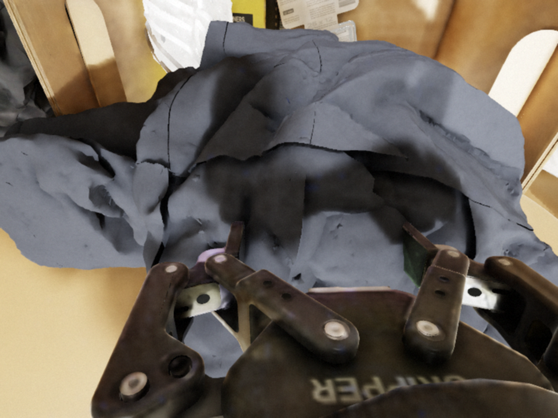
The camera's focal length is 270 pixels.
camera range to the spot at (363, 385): 7 cm
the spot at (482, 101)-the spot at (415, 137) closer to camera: the spot at (415, 137)
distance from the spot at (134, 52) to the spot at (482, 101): 34 cm
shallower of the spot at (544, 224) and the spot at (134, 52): the spot at (134, 52)
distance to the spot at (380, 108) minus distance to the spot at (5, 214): -5 cm
